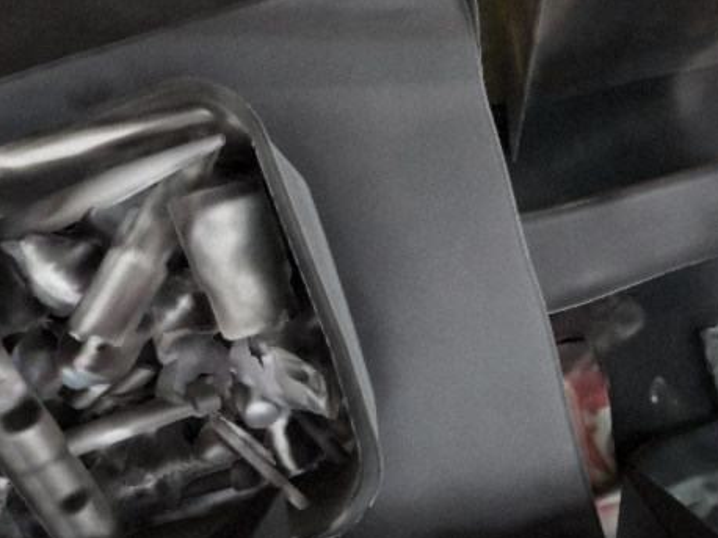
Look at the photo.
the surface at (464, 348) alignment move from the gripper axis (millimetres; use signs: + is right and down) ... [4, 36]
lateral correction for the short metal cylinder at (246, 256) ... left
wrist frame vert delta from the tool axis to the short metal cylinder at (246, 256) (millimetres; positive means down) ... -6
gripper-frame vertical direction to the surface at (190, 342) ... down
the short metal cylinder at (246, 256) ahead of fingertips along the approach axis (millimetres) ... 78
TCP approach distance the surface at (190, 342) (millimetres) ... 90
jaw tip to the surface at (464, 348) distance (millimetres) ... 110
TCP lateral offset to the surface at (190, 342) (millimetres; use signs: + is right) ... -70
